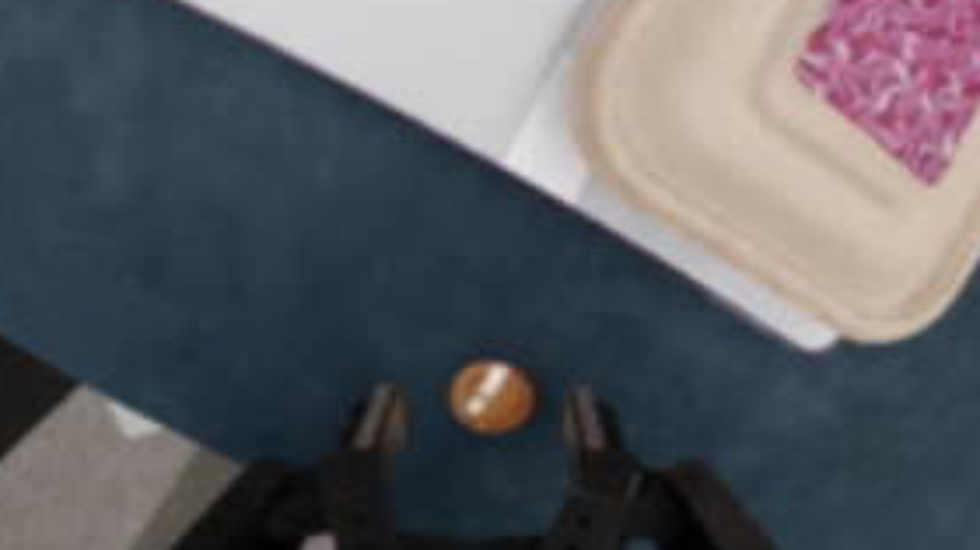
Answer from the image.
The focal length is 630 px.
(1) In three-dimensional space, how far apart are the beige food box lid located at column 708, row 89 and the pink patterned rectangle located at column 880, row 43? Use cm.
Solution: 5.1 cm
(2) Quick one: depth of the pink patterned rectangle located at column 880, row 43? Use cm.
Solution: 13.5 cm
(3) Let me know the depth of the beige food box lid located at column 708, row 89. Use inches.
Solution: 5.6 in
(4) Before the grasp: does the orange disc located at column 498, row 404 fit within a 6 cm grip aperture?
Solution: yes
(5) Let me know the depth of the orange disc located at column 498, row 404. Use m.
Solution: 0.219 m
